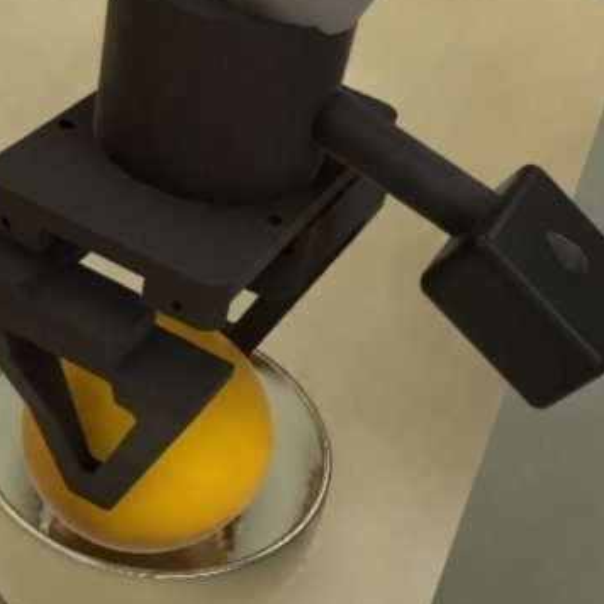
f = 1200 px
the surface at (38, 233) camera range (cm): 26.6
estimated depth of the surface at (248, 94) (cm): 25.8
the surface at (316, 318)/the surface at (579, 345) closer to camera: surface at (579, 345)
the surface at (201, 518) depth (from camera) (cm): 33.9
